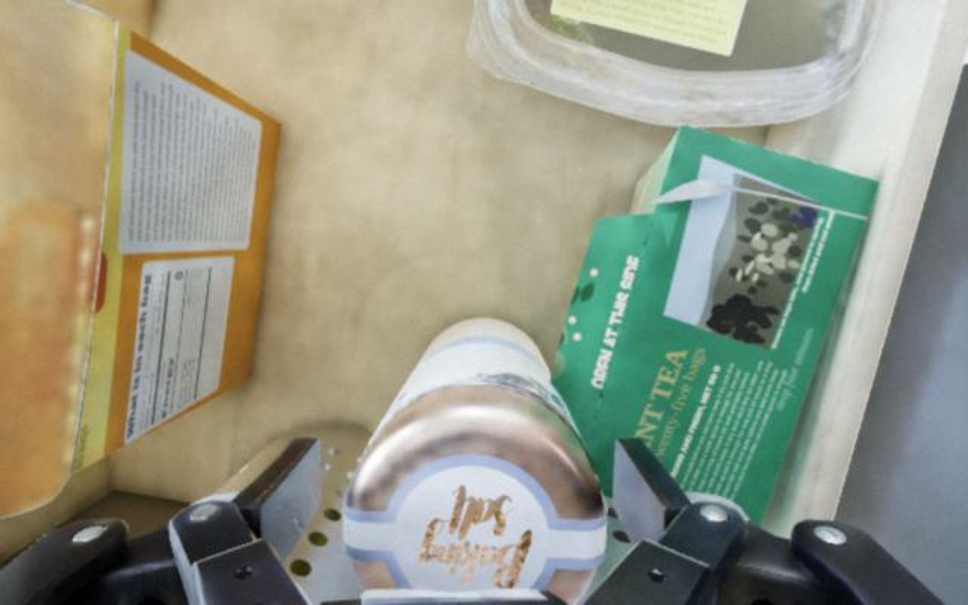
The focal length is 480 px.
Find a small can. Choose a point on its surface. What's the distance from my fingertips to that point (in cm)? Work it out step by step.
Where the fingertips would meet: at (469, 449), depth ≈ 15.2 cm
Small can: at (498, 527), depth ≈ 11.2 cm
Forward = object depth − fingertip depth = 11.2 − 15.2 = -4.0 cm
Right of the fingertips ≈ 0.8 cm
Down from the fingertips ≈ 0.6 cm
Distance = √(forward² + right² + down²) = √((-4.0)² + 0.8² + 0.6²) = 4.1 cm
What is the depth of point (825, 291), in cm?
16.2
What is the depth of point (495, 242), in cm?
24.4
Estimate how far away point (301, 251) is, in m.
0.246
